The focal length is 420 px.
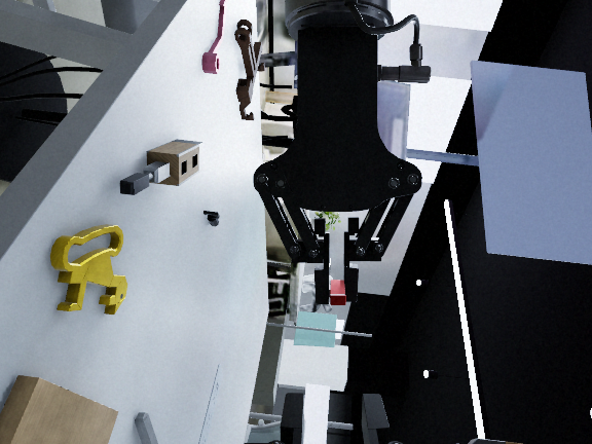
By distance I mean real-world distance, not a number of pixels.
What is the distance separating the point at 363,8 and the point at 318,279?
139mm

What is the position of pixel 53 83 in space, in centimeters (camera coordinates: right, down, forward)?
(-74.1, -42.5, 133.7)

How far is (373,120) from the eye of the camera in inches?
8.62

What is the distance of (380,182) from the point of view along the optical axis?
8.69 inches

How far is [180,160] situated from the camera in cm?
37.1

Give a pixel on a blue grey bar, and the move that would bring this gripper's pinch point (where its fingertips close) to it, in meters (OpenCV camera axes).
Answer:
[141,423], offset (-0.161, 0.115, 0.237)

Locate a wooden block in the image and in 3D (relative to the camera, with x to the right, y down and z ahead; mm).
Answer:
(161, 165), at (-110, -46, 355)

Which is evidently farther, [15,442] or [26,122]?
[26,122]

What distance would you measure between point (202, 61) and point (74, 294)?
1.015 ft

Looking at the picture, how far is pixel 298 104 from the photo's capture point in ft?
0.73

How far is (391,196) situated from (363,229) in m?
0.02

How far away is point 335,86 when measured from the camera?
220mm

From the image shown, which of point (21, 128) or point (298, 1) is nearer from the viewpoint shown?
point (298, 1)

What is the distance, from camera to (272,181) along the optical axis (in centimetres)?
22.6

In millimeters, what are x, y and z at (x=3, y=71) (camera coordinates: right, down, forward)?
(-757, -392, 1138)

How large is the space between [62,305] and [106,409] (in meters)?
0.10

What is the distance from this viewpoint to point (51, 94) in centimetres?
103.5

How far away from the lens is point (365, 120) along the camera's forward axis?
21.9 cm

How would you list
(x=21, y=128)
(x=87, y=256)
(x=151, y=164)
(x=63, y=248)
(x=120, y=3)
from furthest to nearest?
(x=21, y=128) → (x=120, y=3) → (x=151, y=164) → (x=87, y=256) → (x=63, y=248)
